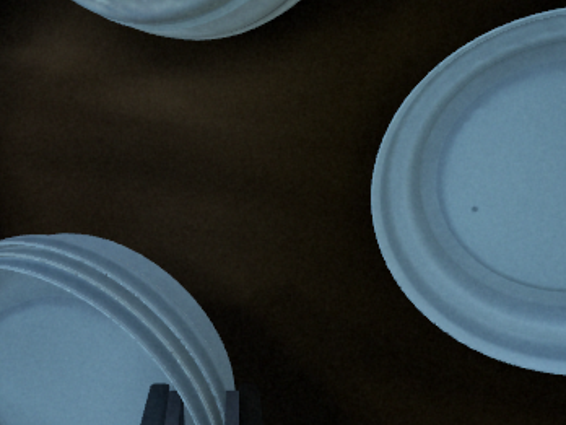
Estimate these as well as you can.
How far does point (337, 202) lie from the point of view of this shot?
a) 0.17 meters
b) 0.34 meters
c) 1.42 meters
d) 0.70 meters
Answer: a
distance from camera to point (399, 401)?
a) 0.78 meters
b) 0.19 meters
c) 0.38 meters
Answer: b
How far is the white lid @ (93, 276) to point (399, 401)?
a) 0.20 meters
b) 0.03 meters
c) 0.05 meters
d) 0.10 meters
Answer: d
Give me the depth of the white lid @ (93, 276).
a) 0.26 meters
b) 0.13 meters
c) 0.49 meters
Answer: b
